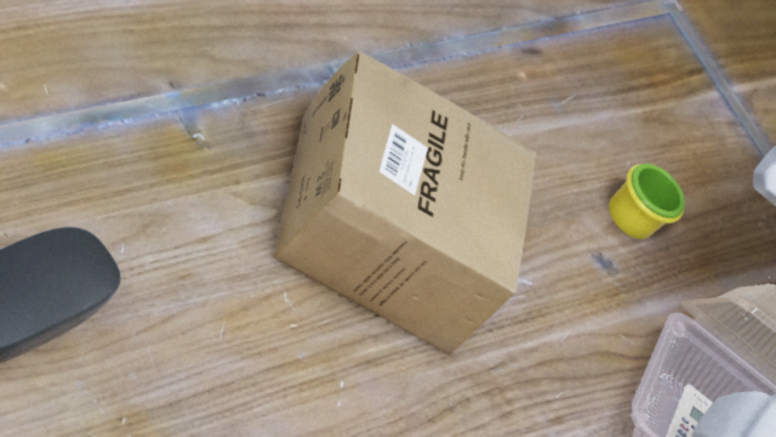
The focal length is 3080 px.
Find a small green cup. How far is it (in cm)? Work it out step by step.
Location: (663, 200)
Opposite edges: (634, 167), (680, 213)
Size in the image = √((680 − 634)² + (213 − 167)²) = 65 px
Real size ≈ 5.1 cm
Depth = focal length × real size ÷ size in the image = 3080 × 5.1 ÷ 65 = 241.7 cm
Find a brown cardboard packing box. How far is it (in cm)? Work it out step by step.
Location: (372, 159)
Opposite edges: (298, 144), (520, 266)
Size in the image = √((520 − 298)² + (266 − 144)²) = 253 px
Real size ≈ 18.8 cm
Depth = focal length × real size ÷ size in the image = 3080 × 18.8 ÷ 253 = 228.9 cm
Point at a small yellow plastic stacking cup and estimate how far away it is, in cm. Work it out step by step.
Location: (635, 219)
Opposite edges: (621, 187), (659, 228)
Size in the image = √((659 − 621)² + (228 − 187)²) = 56 px
Real size ≈ 4.4 cm
Depth = focal length × real size ÷ size in the image = 3080 × 4.4 ÷ 56 = 242.0 cm
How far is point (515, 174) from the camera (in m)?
2.25
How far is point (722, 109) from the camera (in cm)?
260.6
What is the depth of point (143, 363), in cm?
205.4
